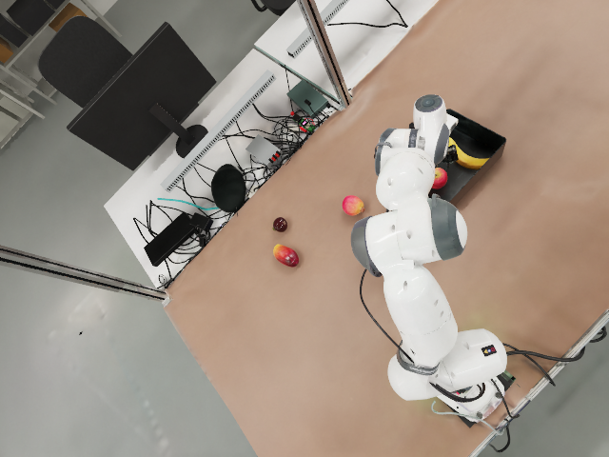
What's the z-distance of the black pouch at x=228, y=188 from the camera in m? Just the number. 1.64
is the camera less than 2 metres away from the pink red fruit at x=355, y=208 Yes.
What distance is the silver grey box at x=269, y=158 from the camera at in m? Just the number. 1.60
Could you tell me how far apart the silver grey box at x=269, y=158 and the pink red fruit at x=355, y=208 really are in m? Just the number. 0.48
